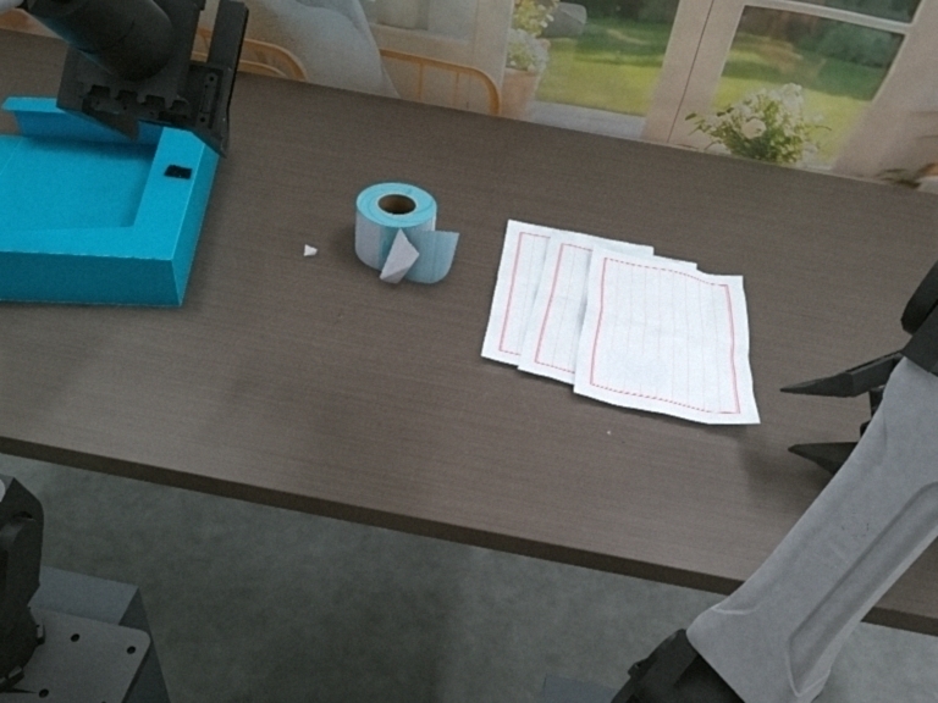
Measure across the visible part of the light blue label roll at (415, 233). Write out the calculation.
True size ≈ 11.0 cm
Edges: (356, 217), (455, 245)
Apparent size = √((455 − 356)² + (245 − 217)²) = 103 px
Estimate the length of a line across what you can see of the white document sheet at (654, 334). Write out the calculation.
True size ≈ 17.8 cm
Edges: (584, 320), (748, 353)
Apparent size = √((748 − 584)² + (353 − 320)²) = 167 px
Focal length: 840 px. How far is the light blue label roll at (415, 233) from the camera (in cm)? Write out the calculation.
Distance = focal length × true size ÷ apparent size = 840 × 11.0 ÷ 103 = 89.7 cm
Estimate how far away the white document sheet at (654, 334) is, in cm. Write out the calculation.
Distance = focal length × true size ÷ apparent size = 840 × 17.8 ÷ 167 = 89.5 cm
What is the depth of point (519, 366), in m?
0.82
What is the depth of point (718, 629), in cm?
45.0
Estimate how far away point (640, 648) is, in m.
1.44
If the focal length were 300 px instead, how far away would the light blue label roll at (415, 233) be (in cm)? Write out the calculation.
Distance = focal length × true size ÷ apparent size = 300 × 11.0 ÷ 103 = 32.0 cm
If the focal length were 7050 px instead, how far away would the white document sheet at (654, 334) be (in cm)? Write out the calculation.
Distance = focal length × true size ÷ apparent size = 7050 × 17.8 ÷ 167 = 751.4 cm
